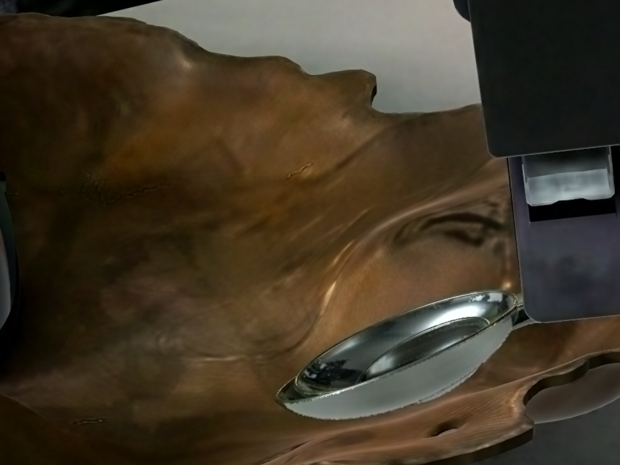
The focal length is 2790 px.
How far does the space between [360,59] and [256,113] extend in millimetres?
117

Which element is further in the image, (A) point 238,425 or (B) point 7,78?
(B) point 7,78

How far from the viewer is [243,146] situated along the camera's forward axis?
2.584ft

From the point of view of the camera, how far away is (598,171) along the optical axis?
0.506m

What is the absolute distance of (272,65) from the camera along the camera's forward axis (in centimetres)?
79.8

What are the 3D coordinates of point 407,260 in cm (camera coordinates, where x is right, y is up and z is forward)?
(2.5, -0.7, 70.6)

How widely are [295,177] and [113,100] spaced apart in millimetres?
69

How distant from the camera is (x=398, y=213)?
0.737 meters

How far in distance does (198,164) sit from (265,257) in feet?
0.154

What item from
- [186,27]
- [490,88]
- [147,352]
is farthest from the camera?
[186,27]

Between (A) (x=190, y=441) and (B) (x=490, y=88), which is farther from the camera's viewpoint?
(A) (x=190, y=441)

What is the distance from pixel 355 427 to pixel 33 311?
0.119 m

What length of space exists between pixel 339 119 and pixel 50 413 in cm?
13.1

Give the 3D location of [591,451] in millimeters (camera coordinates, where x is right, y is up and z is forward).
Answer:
(70, -54, 692)

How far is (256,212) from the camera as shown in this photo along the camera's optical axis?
2.533 feet

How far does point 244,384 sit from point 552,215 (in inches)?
7.68

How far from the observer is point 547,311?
0.531 m

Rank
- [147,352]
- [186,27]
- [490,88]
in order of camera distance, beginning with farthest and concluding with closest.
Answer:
1. [186,27]
2. [147,352]
3. [490,88]

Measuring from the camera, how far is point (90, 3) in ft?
4.449

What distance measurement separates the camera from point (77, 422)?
695 mm

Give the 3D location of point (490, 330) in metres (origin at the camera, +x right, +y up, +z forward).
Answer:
(0.035, -0.019, 0.534)

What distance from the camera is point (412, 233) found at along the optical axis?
0.710 metres

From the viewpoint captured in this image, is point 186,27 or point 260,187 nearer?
point 260,187
